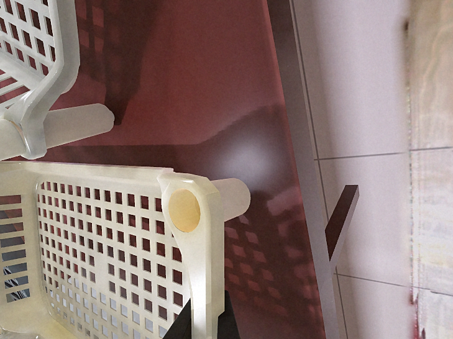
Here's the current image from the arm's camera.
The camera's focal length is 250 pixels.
The white basket located at 40,97 is located 129 millimeters from the end effector's fingertips.
